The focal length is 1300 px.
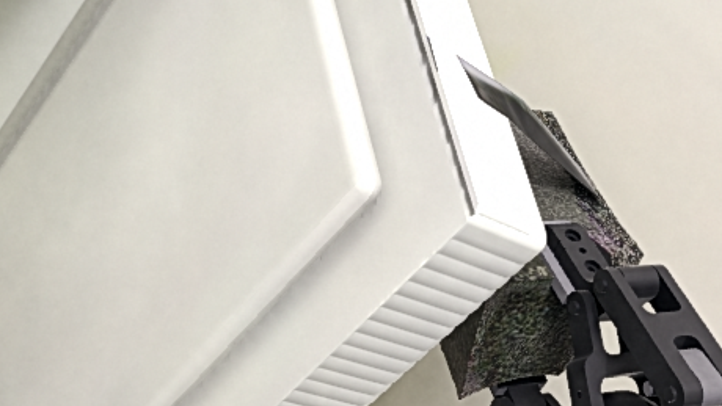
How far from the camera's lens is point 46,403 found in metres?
0.63

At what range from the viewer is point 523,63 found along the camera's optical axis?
0.63 meters

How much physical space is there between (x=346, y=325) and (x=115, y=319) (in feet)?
0.56

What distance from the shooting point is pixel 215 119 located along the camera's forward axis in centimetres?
56.4

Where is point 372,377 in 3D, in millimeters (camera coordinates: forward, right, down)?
(480, 4, 64)

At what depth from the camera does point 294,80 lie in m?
0.52

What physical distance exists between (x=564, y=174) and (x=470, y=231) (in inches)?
4.33

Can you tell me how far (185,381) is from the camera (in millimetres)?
530

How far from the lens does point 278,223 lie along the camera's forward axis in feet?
1.63

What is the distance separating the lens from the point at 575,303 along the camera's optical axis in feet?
1.50

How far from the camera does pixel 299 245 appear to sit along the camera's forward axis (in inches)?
18.93

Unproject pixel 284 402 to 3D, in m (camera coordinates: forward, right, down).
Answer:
(0.482, -0.028, 0.074)

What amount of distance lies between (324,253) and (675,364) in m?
0.14

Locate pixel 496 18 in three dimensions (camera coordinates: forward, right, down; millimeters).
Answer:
(638, 66, -90)

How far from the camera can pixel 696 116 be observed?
23.06 inches
